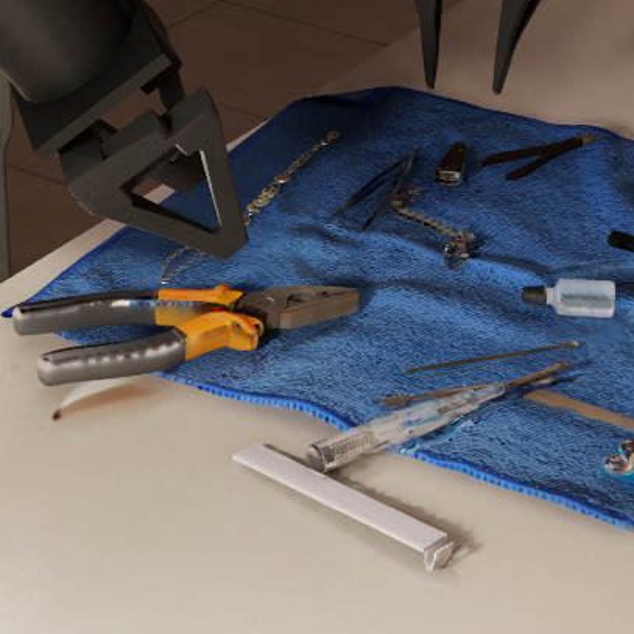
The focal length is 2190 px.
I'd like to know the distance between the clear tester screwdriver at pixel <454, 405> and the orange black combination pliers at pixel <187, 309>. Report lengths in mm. Approx. 139 millimetres.
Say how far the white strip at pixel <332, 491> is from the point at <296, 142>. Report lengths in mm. Approx. 333 millimetres.
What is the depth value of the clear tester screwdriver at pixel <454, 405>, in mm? Approx. 925 millimetres.
